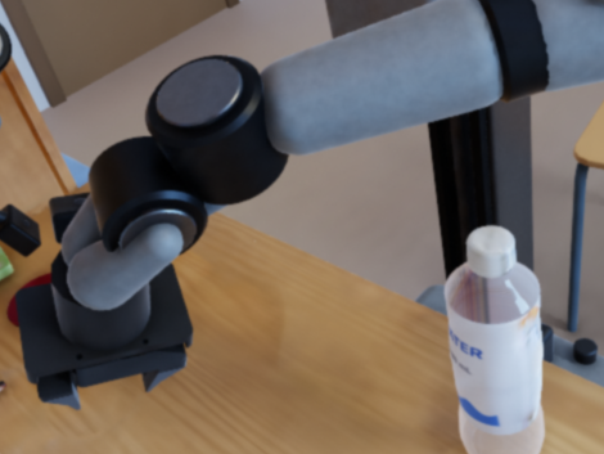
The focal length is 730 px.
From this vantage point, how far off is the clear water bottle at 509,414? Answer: 492 millimetres
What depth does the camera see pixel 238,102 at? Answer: 363 millimetres
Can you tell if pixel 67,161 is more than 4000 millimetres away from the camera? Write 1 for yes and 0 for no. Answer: 0
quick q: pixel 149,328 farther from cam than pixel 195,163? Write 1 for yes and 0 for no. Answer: 1
